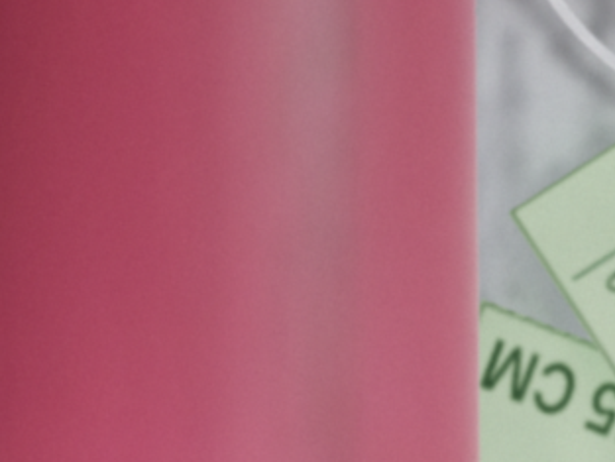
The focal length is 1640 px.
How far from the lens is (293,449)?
84 mm

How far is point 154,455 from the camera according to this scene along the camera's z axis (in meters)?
0.083

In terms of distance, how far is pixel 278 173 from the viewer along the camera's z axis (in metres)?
0.084

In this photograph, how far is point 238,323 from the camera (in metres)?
0.083

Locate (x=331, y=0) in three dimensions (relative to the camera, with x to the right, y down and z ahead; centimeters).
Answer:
(0.1, -1.2, 8.6)

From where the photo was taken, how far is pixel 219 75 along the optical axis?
0.084m

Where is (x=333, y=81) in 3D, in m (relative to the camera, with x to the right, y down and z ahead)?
(0.001, -0.008, 0.086)

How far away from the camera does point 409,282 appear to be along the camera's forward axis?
88 millimetres

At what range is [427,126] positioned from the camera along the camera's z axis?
0.090m

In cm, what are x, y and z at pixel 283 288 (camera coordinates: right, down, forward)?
(-0.1, 0.3, 8.4)

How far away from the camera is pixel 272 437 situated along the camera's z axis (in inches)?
3.28

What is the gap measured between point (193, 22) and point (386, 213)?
0.047 ft

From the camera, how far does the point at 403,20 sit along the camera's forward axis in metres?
0.089
